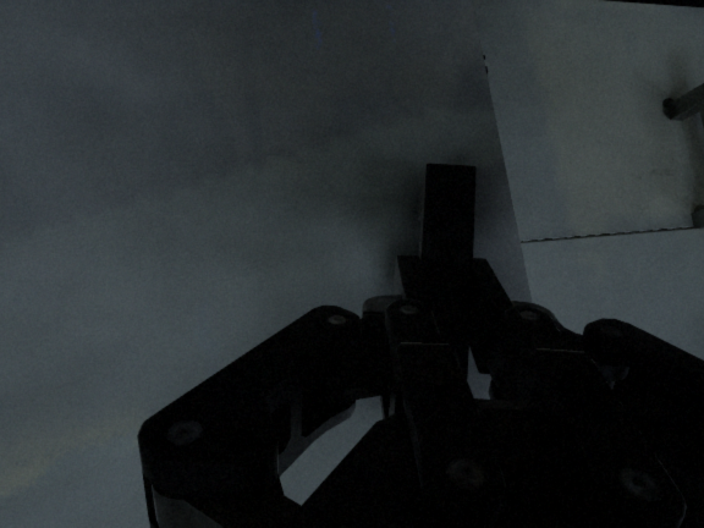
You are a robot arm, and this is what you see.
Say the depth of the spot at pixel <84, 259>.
Relative to the camera, the spot at pixel <84, 259> sits at a depth of 19.0 cm.

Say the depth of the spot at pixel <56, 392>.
Relative to the camera, the spot at pixel <56, 392> sits at a depth of 18.2 cm.

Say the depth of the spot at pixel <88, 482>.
Relative to the camera, the spot at pixel <88, 482> sits at a depth of 17.7 cm.

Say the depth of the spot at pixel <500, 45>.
Relative to the camera, the spot at pixel <500, 45> sits at a depth of 31.8 cm.

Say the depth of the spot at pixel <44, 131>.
Relative to the camera, the spot at pixel <44, 131> sits at a depth of 19.9 cm.

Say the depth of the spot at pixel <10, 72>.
Relative to the camera, the spot at pixel <10, 72> sits at a depth of 20.3 cm.

